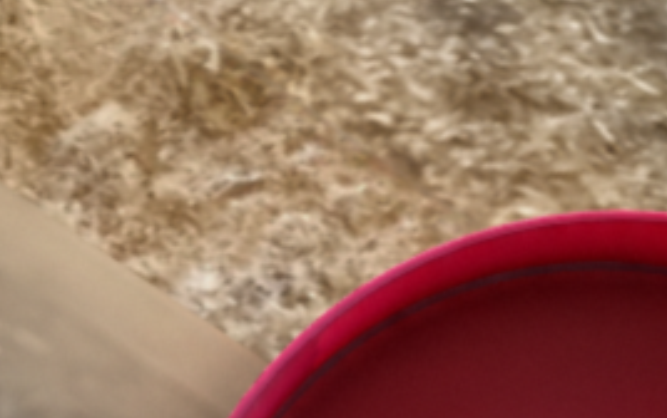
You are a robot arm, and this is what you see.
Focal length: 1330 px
- So is the spot at (491, 371) further from the camera than 110 mm, would you say? True or false?
- true
- camera to the spot at (536, 279) distance pls
- That's 188 mm.
- what depth is the spot at (538, 222) at
- The spot at (538, 222) sits about 174 mm away.
- At what distance from the camera does the spot at (424, 267) appear?
- It's about 173 mm away.
- Find the distance between the spot at (255, 399) and the camera.
- The camera is 165 mm from the spot at (255, 399).
- Using depth, how far is the spot at (536, 279) from the spot at (538, 222)?
- 16 mm or so.
- From where this photo was taken, how far away is the spot at (663, 354)?
- The spot at (663, 354) sits about 184 mm away.
